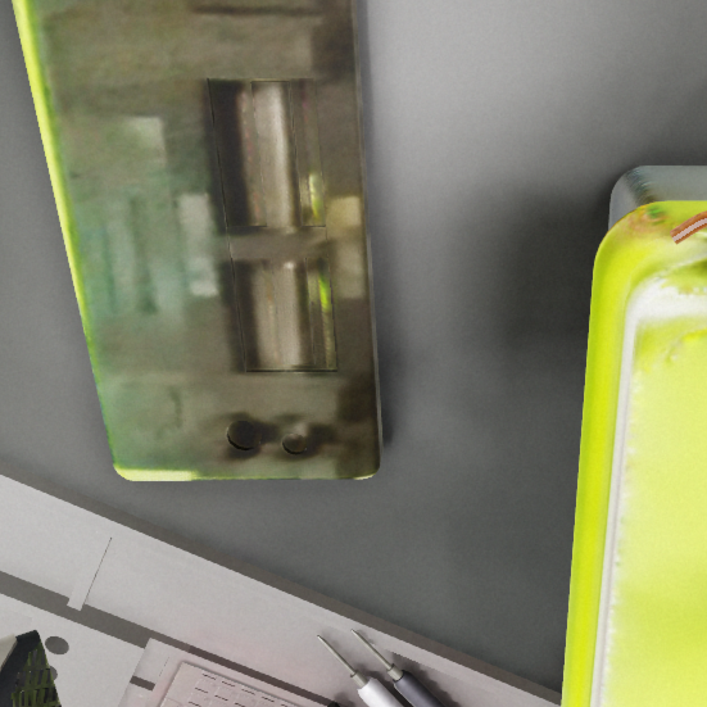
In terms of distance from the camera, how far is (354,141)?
24.9 cm

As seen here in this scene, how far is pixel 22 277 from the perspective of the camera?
292mm

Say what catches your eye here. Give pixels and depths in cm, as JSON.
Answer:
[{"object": "precision screwdriver", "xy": [409, 681], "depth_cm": 32.0}, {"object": "flat rectangular case", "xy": [266, 343], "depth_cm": 27.6}]

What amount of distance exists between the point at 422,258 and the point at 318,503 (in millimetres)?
88

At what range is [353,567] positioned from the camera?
31.8 centimetres

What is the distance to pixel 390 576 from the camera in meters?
0.318

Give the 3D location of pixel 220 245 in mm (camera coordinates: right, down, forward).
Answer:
(-33, -27, 265)

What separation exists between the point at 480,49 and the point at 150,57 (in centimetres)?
7.9

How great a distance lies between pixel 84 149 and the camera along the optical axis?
260 millimetres

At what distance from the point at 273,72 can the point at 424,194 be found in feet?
0.160

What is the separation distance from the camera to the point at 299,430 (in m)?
0.284

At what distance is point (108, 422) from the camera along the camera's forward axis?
0.956 feet

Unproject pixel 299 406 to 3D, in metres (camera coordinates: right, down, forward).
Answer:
(-0.014, 0.016, 0.281)

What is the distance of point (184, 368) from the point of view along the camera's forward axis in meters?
0.281
